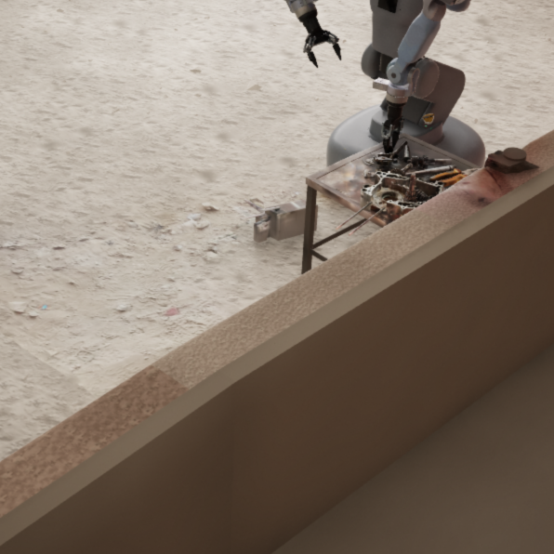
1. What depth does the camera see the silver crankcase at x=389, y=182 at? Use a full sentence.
Measured from the camera, the silver crankcase at x=389, y=182 is 4.3 m away.
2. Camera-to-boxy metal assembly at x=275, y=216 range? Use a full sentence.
Looking through the camera, the boxy metal assembly at x=275, y=216 is about 4.8 m away.
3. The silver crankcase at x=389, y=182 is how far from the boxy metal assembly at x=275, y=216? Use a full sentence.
The vector from the boxy metal assembly at x=275, y=216 to the silver crankcase at x=389, y=182 has a length of 0.6 m.
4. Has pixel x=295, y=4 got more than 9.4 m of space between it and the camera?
no
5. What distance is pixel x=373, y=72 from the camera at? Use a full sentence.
From the viewpoint of this photo, pixel x=373, y=72 is 4.8 m away.
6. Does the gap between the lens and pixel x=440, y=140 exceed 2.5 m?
yes
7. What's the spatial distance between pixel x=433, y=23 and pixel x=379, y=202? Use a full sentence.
Measured in 3D, the distance from pixel x=433, y=23 to pixel x=379, y=202 is 0.6 m.
